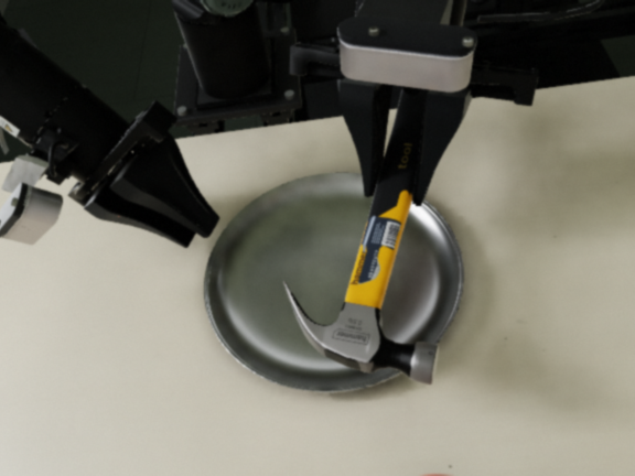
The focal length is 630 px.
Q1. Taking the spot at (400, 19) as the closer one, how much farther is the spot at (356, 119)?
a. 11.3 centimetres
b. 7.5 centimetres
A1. b

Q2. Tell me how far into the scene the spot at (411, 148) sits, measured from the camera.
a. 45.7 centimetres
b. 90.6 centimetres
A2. a

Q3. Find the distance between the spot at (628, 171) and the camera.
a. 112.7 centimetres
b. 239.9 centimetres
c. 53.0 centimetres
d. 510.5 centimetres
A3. c

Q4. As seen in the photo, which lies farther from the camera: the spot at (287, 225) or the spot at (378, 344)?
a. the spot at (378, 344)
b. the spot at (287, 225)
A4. b

